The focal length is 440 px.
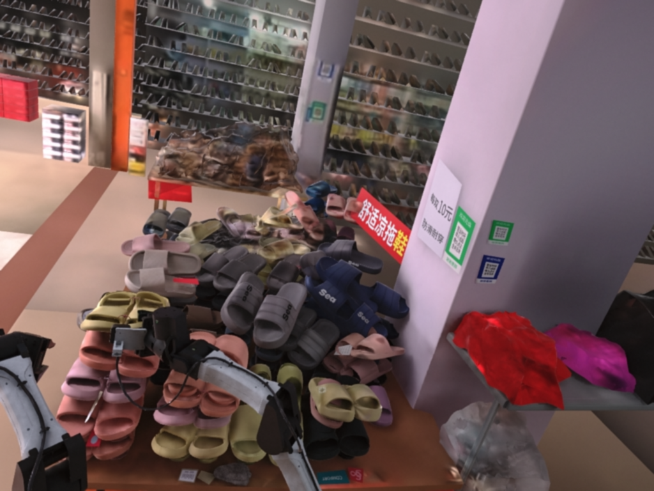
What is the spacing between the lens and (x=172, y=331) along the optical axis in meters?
1.004

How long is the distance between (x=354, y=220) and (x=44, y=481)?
166.9 centimetres

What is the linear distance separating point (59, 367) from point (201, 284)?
4.400 feet

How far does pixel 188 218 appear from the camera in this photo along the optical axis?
2176 mm

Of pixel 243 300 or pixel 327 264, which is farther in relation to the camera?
pixel 327 264

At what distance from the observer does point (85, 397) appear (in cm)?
110.1

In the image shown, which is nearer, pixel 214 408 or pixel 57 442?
pixel 57 442

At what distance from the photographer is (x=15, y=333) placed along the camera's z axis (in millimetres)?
807

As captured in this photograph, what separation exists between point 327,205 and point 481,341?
1.121 metres

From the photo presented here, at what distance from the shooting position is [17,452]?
195.8 centimetres

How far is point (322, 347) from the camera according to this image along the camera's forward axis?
5.023ft

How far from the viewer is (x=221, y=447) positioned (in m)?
1.180

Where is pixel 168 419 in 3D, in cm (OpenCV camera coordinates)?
(-40.6, 44.8, 114.4)

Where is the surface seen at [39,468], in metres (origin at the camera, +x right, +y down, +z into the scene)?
(-0.437, 0.340, 0.677)

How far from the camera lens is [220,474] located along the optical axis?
3.945ft

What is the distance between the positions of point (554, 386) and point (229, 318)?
100.4 centimetres

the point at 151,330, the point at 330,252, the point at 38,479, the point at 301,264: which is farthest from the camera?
the point at 330,252

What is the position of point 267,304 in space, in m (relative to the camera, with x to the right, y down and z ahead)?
(-0.199, 0.199, 1.495)

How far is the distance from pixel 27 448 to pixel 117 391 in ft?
1.565

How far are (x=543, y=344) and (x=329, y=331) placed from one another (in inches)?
27.81

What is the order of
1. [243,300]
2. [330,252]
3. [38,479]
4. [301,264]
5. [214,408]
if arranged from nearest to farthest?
1. [38,479]
2. [214,408]
3. [243,300]
4. [301,264]
5. [330,252]

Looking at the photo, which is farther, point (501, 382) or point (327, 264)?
point (327, 264)

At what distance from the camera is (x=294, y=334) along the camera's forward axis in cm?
153.4
